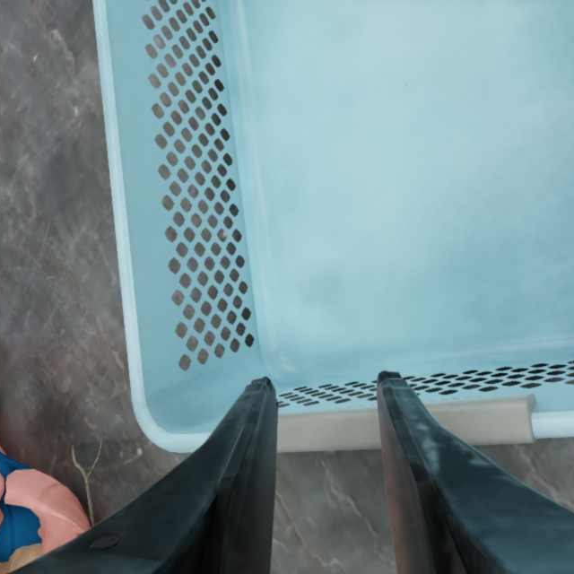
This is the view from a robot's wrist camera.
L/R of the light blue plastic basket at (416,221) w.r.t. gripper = right
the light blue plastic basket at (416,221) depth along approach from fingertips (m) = 0.122
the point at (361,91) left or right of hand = right
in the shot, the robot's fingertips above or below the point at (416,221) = below
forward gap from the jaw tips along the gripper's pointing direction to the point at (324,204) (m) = 0.148
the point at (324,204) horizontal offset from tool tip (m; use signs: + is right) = +0.004
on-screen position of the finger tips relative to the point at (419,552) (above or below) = above
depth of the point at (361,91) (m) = 0.288
